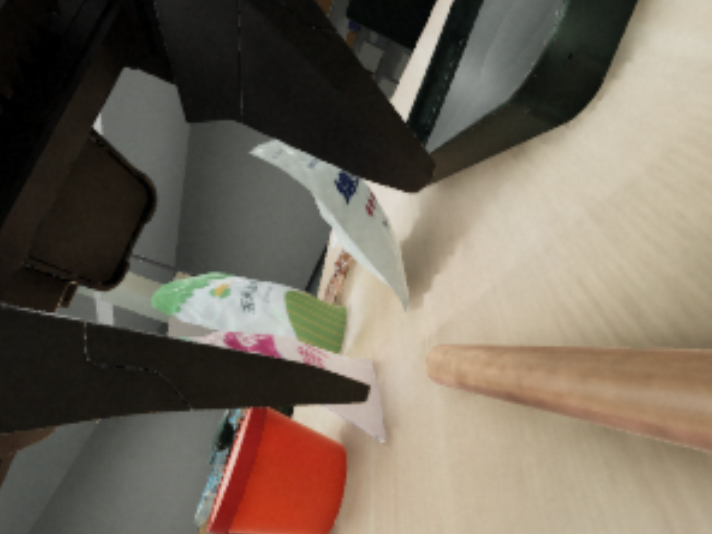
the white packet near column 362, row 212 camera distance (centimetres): 31.3
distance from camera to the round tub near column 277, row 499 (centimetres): 27.3
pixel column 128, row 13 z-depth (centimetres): 8.0
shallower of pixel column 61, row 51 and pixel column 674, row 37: pixel column 61, row 51
